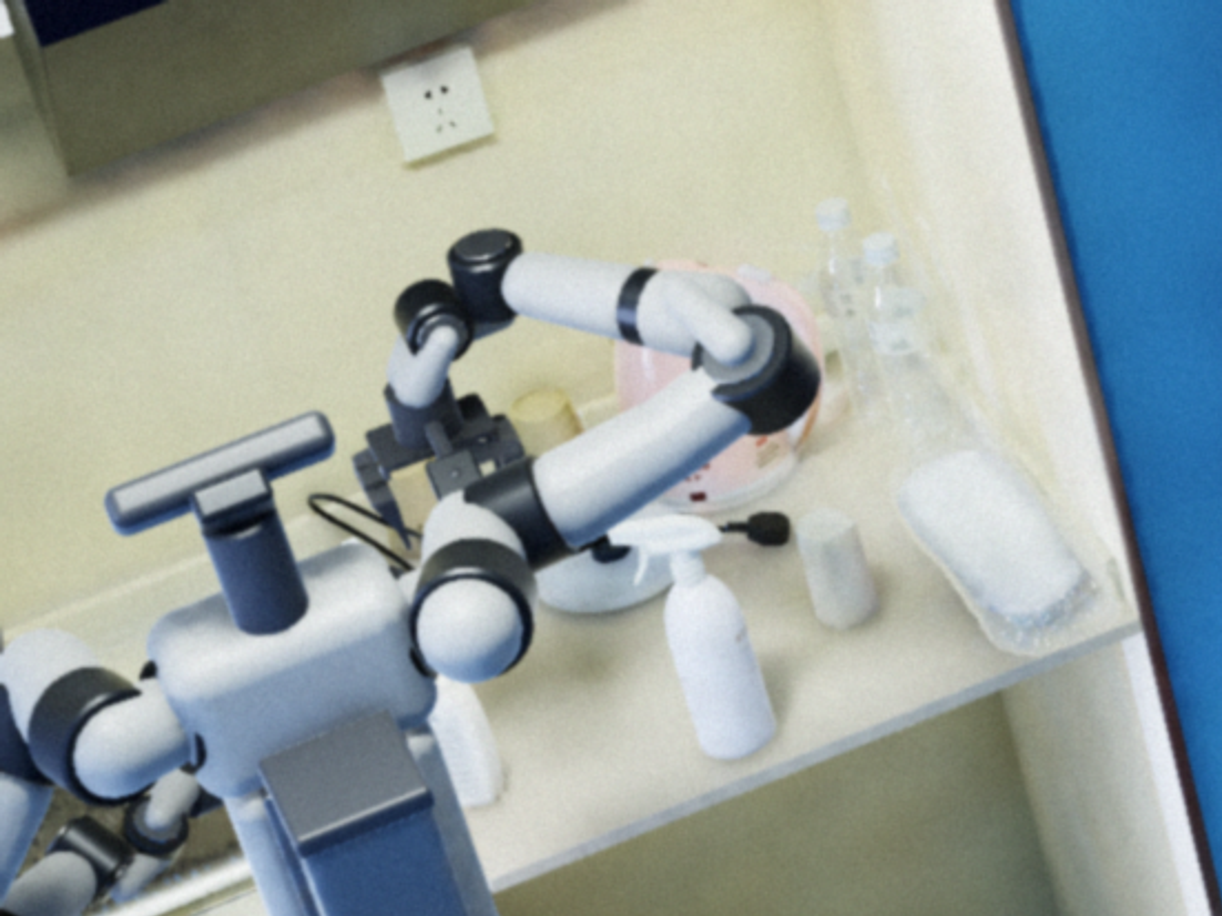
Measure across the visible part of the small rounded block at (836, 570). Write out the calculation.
True span ≈ 11.2 cm
Edges: (819, 508), (853, 627)
Span in pixels = √((853 − 819)² + (627 − 508)²) = 124 px
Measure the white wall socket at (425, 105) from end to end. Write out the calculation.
True span ≈ 9.1 cm
Edges: (390, 117), (483, 86)
Span in pixels = √((483 − 390)² + (117 − 86)²) = 98 px
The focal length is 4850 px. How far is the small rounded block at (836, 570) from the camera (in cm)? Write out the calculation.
Depth = focal length × true span / span in pixels = 4850 × 11.2 / 124 = 438.1 cm
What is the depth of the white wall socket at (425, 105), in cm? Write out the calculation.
Depth = focal length × true span / span in pixels = 4850 × 9.1 / 98 = 450.4 cm
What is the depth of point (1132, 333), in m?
4.126
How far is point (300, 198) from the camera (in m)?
4.508
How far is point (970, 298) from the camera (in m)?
4.454
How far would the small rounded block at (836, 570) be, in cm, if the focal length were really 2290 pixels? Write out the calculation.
Depth = focal length × true span / span in pixels = 2290 × 11.2 / 124 = 206.8 cm
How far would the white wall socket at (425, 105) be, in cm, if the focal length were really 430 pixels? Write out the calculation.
Depth = focal length × true span / span in pixels = 430 × 9.1 / 98 = 39.9 cm
